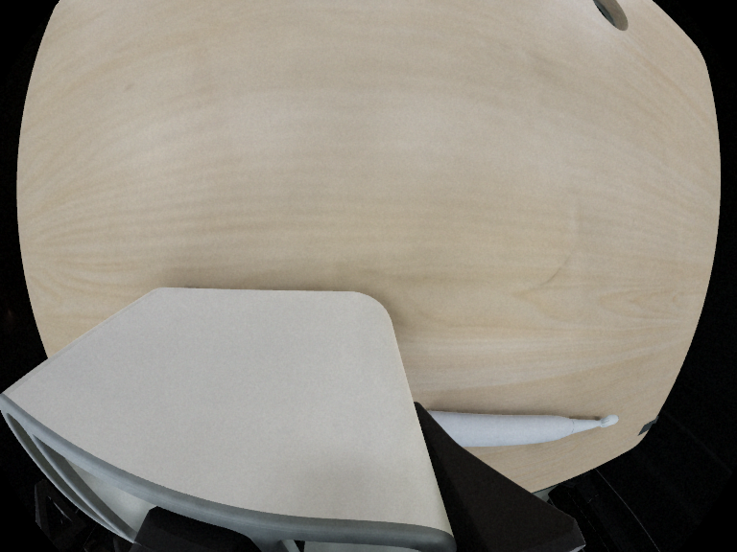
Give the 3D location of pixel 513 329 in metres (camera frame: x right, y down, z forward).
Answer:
(0.095, 0.035, 0.167)

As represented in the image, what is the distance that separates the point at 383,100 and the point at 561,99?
0.386 ft

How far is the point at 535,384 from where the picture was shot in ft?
0.599

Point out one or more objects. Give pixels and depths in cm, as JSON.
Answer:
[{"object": "white toothbrush holder", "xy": [228, 421], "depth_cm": 5.0}, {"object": "white electric toothbrush", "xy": [526, 433], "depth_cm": 16.8}]

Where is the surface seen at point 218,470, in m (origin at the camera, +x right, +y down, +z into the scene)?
(-0.027, 0.034, 0.037)

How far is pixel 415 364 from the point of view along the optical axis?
0.169m

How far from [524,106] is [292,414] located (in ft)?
0.605

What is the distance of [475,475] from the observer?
50 mm

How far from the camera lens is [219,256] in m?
0.145

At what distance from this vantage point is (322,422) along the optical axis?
53 millimetres

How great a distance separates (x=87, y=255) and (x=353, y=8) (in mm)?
243

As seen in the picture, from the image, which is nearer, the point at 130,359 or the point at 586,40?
the point at 130,359

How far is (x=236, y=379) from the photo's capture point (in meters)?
0.065

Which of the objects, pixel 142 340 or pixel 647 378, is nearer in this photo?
pixel 142 340

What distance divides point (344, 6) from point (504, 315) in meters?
0.210

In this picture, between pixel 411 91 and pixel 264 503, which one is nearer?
pixel 264 503

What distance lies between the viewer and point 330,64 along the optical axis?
12.1 cm

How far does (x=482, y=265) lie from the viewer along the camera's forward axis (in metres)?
0.154
